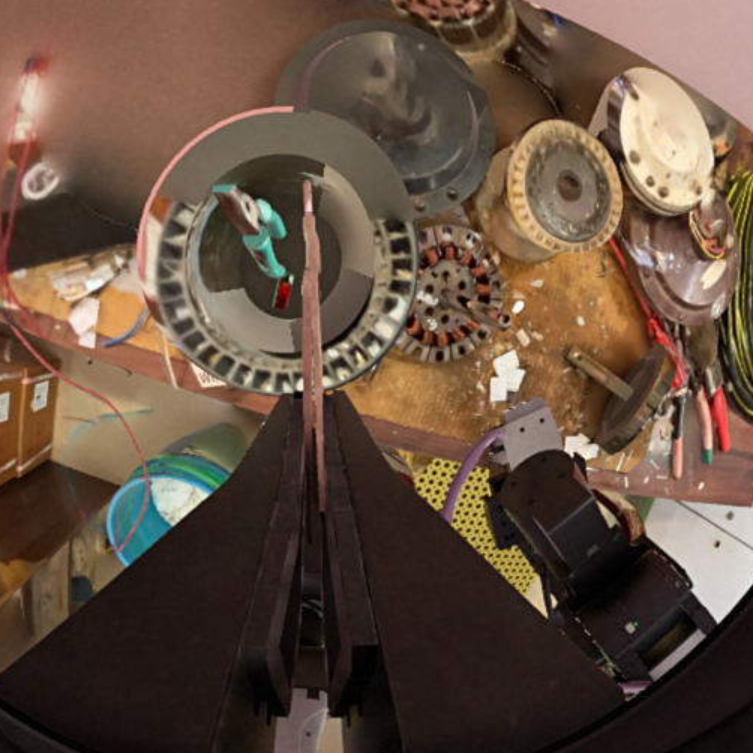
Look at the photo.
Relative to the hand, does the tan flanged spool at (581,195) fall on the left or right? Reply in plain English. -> Right, that's it.
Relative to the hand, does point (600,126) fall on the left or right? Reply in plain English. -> Right, that's it.
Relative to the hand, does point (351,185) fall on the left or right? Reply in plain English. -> Right, that's it.
